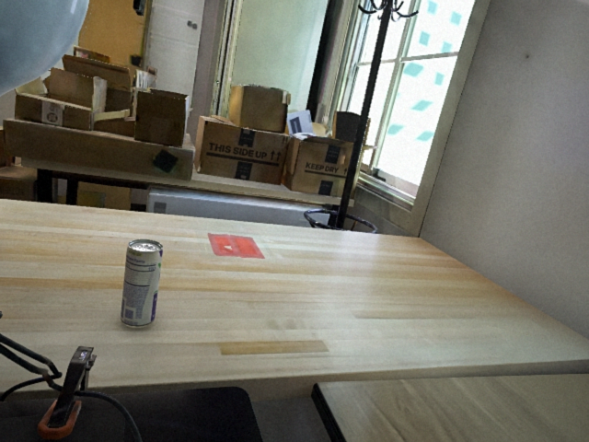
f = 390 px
What is the depth separation between the can @ x=138, y=277 and the coat stand @ x=380, y=40, the farther of the two? A rough figure will do.
Answer:
35 inches
the camera and the red rectangle @ x=258, y=253 less than 30 inches apart? (Y/N)
Answer:
N
point x=279, y=185 further from lens than the flat carton @ x=52, y=141
(Y/N)
Answer:
Y
At what distance from the camera does point x=93, y=174 appear? A rough figure will do.
Answer:
64 inches
Tell me the distance from the viewpoint to point x=84, y=402. A rough figure will do.
Answer:
17 inches
In the actual world, the can @ x=138, y=277 is how far from point x=548, y=31? A rough figure will do.
Answer:
50 inches
